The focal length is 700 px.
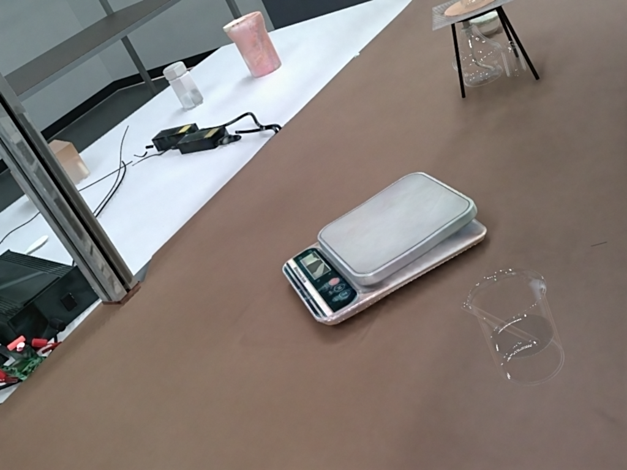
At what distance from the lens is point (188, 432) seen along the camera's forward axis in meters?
0.65

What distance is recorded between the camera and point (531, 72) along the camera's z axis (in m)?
1.02

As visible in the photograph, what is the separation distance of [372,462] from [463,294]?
7.66 inches

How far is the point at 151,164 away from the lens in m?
1.45

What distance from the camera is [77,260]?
0.91m

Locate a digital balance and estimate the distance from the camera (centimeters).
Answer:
[393,243], 69.9 centimeters

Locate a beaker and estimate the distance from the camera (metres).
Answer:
(523, 361), 0.505 metres

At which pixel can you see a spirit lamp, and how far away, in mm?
(487, 68), 1037 mm

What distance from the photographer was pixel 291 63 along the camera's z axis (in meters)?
1.68

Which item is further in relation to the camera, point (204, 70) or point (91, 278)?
point (204, 70)

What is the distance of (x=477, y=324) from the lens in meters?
0.60

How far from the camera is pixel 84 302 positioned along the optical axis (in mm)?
972

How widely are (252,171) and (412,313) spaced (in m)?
0.56

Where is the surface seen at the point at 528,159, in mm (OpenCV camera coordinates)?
(249, -88, 808)

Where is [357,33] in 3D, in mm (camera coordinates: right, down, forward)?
(105, -475, 1649)

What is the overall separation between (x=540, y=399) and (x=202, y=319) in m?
0.42

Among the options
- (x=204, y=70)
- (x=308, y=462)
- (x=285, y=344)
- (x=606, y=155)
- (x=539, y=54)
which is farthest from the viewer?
(x=204, y=70)

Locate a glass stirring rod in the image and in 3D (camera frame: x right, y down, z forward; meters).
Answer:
(488, 317), at (0.117, 0.056, 0.469)

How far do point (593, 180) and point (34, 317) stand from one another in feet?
2.33

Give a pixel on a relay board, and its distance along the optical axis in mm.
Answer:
[26, 360], 902 mm

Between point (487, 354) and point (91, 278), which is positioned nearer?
point (487, 354)

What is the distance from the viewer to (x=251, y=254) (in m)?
0.90

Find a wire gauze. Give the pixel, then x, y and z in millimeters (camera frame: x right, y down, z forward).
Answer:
(442, 17), at (187, -315, 1010)
